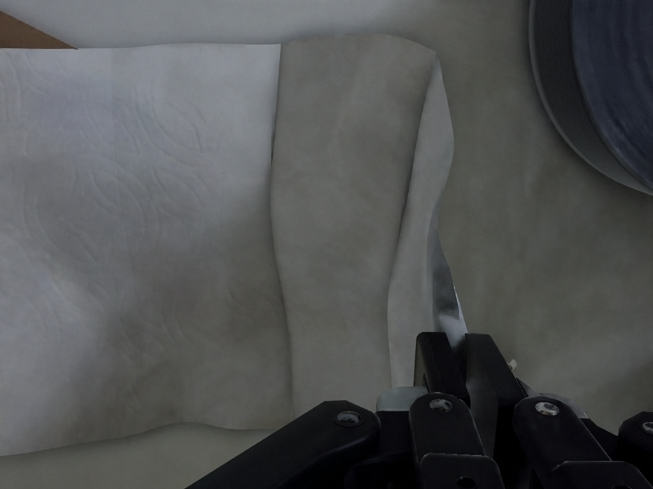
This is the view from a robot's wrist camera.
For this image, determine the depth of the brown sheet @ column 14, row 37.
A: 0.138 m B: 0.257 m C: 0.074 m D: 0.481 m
B
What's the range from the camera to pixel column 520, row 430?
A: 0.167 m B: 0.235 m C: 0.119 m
C
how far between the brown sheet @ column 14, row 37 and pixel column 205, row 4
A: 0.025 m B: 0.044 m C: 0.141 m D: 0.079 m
D
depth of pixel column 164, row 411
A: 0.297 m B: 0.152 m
A
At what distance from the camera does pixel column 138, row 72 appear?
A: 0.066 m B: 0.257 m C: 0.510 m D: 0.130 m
B
